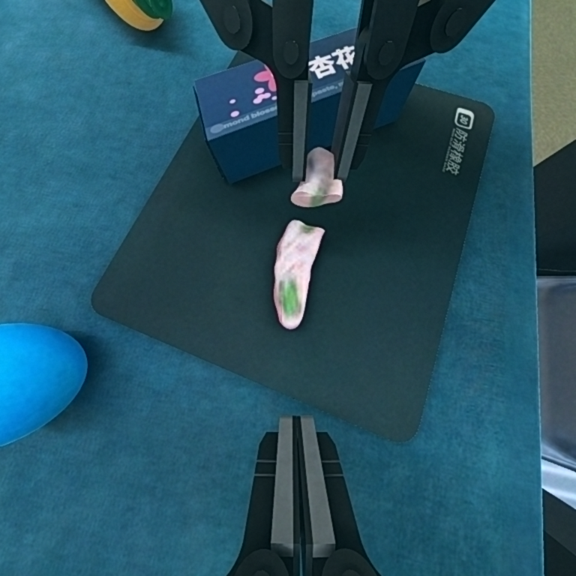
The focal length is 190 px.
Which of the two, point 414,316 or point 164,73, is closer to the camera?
point 414,316

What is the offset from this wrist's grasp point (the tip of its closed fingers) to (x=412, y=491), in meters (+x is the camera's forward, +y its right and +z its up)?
(0.046, 0.074, -0.065)

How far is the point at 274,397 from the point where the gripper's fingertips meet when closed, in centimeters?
5.9

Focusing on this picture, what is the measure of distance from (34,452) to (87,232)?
15.5 cm

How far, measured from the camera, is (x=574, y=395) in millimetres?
226

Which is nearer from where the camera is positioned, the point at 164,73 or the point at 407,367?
the point at 407,367

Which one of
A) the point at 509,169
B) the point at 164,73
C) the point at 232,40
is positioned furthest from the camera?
the point at 164,73

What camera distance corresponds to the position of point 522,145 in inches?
6.68

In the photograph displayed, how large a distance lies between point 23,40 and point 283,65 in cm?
35.0

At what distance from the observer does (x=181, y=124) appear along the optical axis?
176 mm

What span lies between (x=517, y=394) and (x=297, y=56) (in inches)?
8.79

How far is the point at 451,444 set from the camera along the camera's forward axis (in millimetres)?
125

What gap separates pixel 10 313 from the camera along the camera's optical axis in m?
0.144

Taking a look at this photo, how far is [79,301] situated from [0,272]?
7.1cm

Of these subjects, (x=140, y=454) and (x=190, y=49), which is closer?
(x=140, y=454)

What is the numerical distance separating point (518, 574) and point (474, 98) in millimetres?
353

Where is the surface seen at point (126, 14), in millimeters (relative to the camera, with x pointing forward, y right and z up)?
(178, -149, 252)

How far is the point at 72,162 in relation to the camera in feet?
0.555

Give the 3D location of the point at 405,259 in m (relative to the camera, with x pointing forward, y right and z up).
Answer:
(0.147, 0.090, 0.022)

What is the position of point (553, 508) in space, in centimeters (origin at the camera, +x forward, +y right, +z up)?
(25.5, 35.1, -29.2)

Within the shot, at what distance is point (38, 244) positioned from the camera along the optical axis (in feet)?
0.506

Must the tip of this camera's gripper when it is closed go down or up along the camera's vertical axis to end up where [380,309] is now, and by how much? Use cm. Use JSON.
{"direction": "up", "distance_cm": 4.7}

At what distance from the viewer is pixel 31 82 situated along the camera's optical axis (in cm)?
18.7

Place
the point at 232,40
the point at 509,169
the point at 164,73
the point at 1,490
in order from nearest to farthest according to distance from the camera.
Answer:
the point at 232,40, the point at 1,490, the point at 509,169, the point at 164,73

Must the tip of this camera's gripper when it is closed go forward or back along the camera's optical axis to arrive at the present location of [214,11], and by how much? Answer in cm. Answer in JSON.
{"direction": "back", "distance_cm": 1.7}

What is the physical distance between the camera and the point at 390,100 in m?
0.152

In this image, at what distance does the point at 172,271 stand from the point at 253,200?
8.5cm
